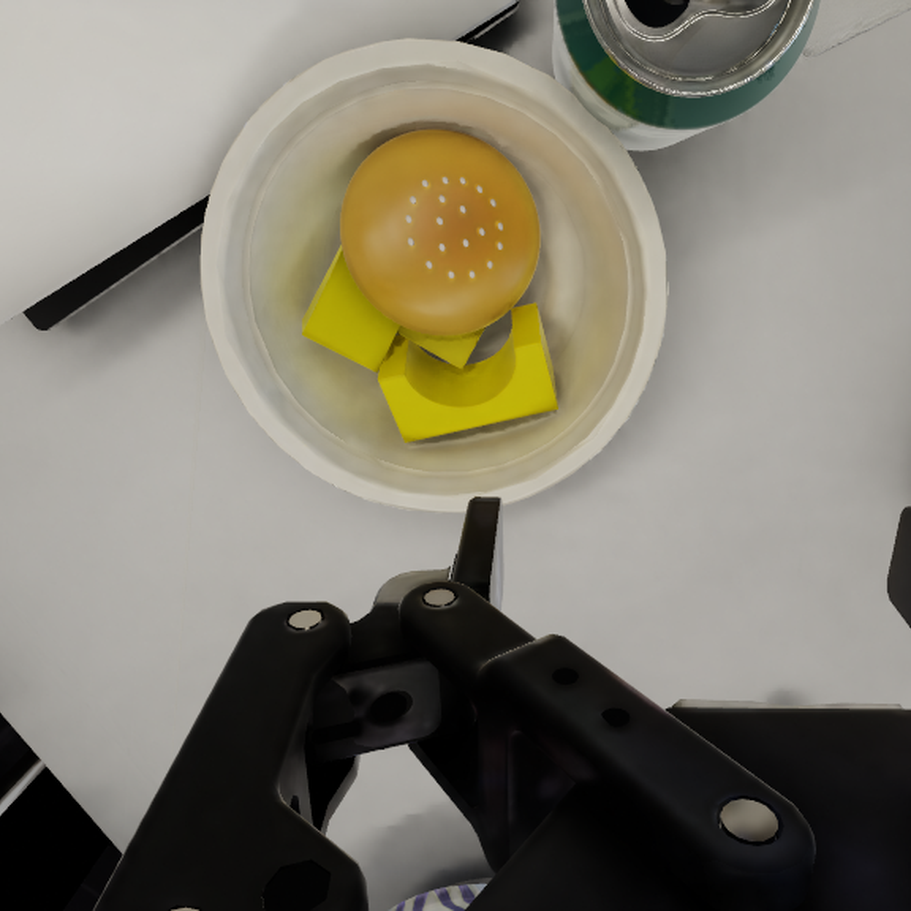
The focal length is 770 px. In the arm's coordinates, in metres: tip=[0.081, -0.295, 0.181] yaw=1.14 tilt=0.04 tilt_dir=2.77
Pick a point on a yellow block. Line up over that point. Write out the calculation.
Yellow block: pixel (334, 328)
Where the gripper would land: (626, 366)
Offset right in the image ≈ -0.109 m
Offset up in the image ≈ 0.020 m
Image right, in the arm's axes = (cos(yaw), sin(yaw)) = (cos(1.14), sin(1.14)) = (0.418, 0.909)
Image up, in the arm's axes = (-sin(yaw), cos(yaw)) = (-0.909, 0.418)
Move = offset right × image right + offset up × image up = -0.109 × (0.418, 0.909) + 0.020 × (-0.909, 0.418) = (-0.064, -0.091) m
Goal = tip + move = (0.081, -0.295) + (-0.064, -0.091) = (0.017, -0.386) m
Length of the move = √((-0.064)² + (-0.091)²) = 0.111 m
Lined up already (within 0.02 m)? 0.111 ≥ 0.02, so no
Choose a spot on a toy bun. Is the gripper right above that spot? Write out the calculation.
Toy bun: pixel (462, 242)
Where the gripper would land: (626, 366)
Offset right in the image ≈ -0.064 m
Offset up in the image ≈ 0.051 m
Image right, in the arm's axes = (cos(yaw), sin(yaw)) = (cos(1.14), sin(1.14)) = (0.418, 0.909)
Image up, in the arm's axes = (-sin(yaw), cos(yaw)) = (-0.909, 0.418)
Move = offset right × image right + offset up × image up = -0.064 × (0.418, 0.909) + 0.051 × (-0.909, 0.418) = (-0.073, -0.037) m
Goal = tip + move = (0.081, -0.295) + (-0.073, -0.037) = (0.008, -0.332) m
Length of the move = √((-0.073)² + (-0.037)²) = 0.082 m
Lined up (within 0.02 m)? 0.082 ≥ 0.02, so no
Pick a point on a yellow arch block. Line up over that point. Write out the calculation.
Yellow arch block: pixel (415, 375)
Where the gripper would land: (626, 366)
Offset right in the image ≈ -0.082 m
Offset up in the image ≈ 0.003 m
Image right, in the arm's axes = (cos(yaw), sin(yaw)) = (cos(1.14), sin(1.14)) = (0.418, 0.909)
Image up, in the arm's axes = (-sin(yaw), cos(yaw)) = (-0.909, 0.418)
Move = offset right × image right + offset up × image up = -0.082 × (0.418, 0.909) + 0.003 × (-0.909, 0.418) = (-0.037, -0.073) m
Goal = tip + move = (0.081, -0.295) + (-0.037, -0.073) = (0.044, -0.368) m
Length of the move = √((-0.037)² + (-0.073)²) = 0.082 m
Lined up already (within 0.02 m)? 0.082 ≥ 0.02, so no
